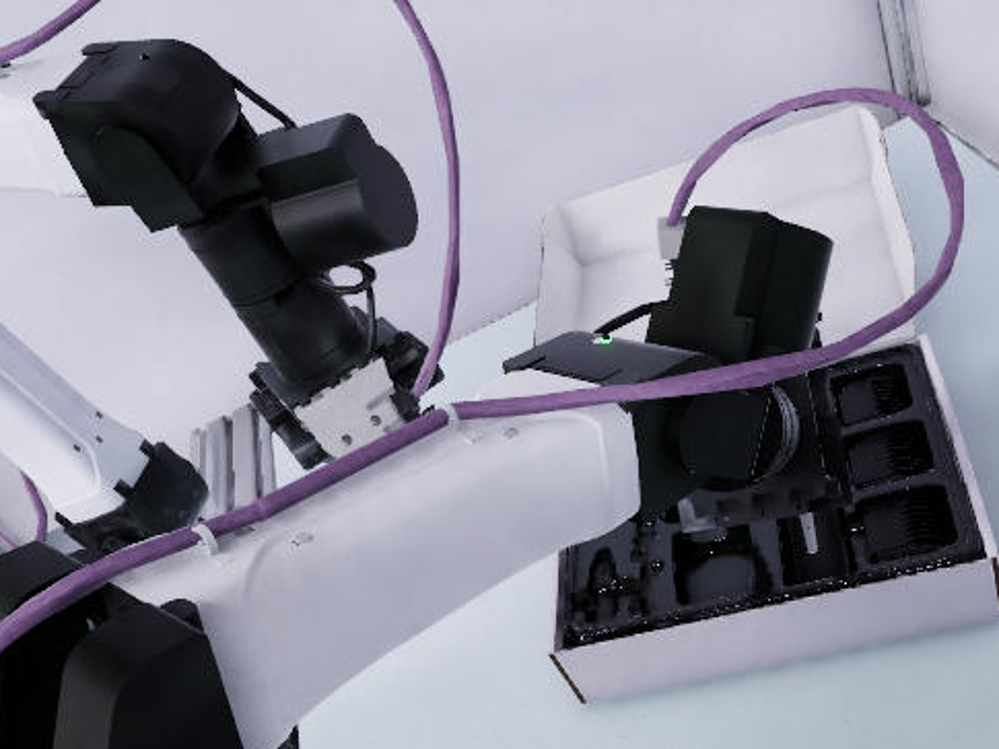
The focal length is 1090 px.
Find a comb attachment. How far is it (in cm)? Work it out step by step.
Pixel: (876, 459)
Edges: (850, 467), (922, 449)
Apparent span = √((922 - 850)² + (467 - 449)²) = 74 px
Actual span ≈ 4.9 cm
Depth = focal length · actual span / apparent span = 1090 · 4.9 / 74 = 72.2 cm
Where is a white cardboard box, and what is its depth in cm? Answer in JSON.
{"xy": [864, 620], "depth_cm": 65.3}
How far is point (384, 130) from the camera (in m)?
0.99
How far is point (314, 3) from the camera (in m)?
0.91
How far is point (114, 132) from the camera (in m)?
0.52
